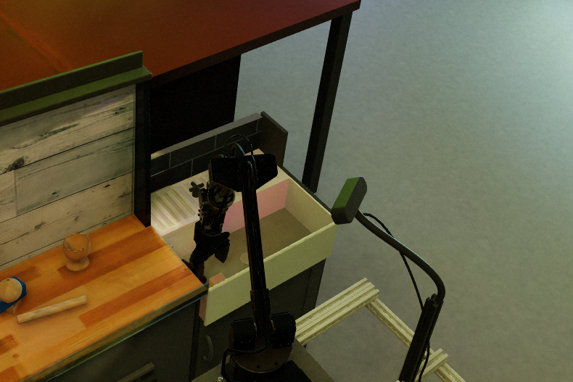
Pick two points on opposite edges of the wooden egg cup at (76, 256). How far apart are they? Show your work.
Physical size ≈ 7.2 cm
Endpoints: (76, 232), (76, 271)
Size in the image = 271 - 232 = 39 px
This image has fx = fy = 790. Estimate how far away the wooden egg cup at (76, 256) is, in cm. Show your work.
Distance from the camera = focal length * physical size / size in the image = 790 * 7.2 / 39 = 145.8 cm
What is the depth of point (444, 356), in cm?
139.1
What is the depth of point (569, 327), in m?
2.283
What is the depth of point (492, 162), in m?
2.854
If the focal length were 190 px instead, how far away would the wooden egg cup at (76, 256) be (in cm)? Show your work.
Distance from the camera = focal length * physical size / size in the image = 190 * 7.2 / 39 = 35.1 cm
